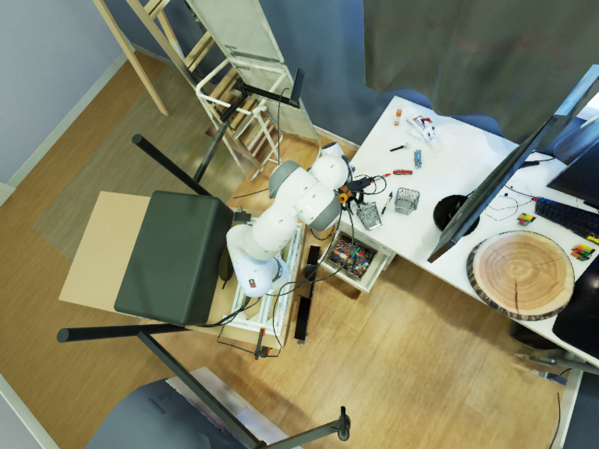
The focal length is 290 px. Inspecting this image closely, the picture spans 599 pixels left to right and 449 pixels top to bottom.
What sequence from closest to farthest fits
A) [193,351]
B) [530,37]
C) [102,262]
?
1. [530,37]
2. [102,262]
3. [193,351]

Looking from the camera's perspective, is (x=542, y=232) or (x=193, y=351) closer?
(x=542, y=232)

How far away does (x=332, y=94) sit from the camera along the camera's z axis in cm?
189.6

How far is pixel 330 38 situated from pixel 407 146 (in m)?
0.68

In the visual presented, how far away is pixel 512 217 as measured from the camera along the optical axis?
1.30 m

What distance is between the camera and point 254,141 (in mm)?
2508

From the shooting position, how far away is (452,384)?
1.77 meters

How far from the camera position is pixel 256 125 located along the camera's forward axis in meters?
2.55

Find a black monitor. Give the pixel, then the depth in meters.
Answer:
(466,209), 0.982 meters

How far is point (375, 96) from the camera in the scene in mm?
1682

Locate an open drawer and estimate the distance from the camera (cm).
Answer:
[352, 282], 159.5 cm

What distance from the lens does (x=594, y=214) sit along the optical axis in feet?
4.04

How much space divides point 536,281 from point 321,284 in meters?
1.23

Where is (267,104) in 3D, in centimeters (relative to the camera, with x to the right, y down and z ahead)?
(-21.6, -80.5, 196.5)

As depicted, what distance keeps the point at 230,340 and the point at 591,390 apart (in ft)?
6.81

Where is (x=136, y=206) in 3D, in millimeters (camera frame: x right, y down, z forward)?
(-889, -95, 1600)

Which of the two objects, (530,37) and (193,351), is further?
(193,351)

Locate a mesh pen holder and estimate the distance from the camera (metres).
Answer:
(398,202), 1.404 metres

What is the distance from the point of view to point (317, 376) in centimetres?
191.5

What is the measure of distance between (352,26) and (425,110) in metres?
0.55

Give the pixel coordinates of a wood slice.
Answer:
(508,259)
